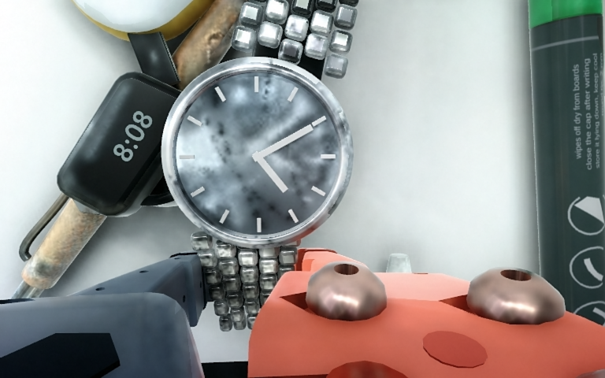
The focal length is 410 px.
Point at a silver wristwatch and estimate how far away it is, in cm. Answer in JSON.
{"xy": [268, 135], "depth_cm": 8.3}
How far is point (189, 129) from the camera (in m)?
0.08
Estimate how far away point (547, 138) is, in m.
0.11
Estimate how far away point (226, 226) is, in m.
0.09
